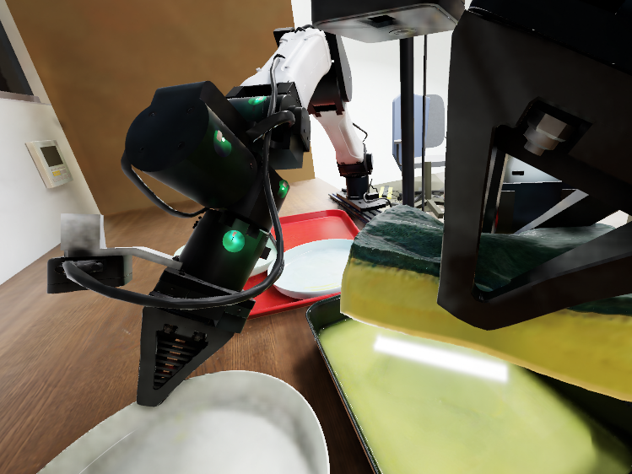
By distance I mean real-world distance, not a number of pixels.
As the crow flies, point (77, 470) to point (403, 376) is 24.6 centimeters.
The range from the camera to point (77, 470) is 22.8 centimeters.
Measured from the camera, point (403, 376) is 28.1 centimeters away.
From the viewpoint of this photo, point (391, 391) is 27.0 centimeters away.
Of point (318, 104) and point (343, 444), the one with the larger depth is point (318, 104).
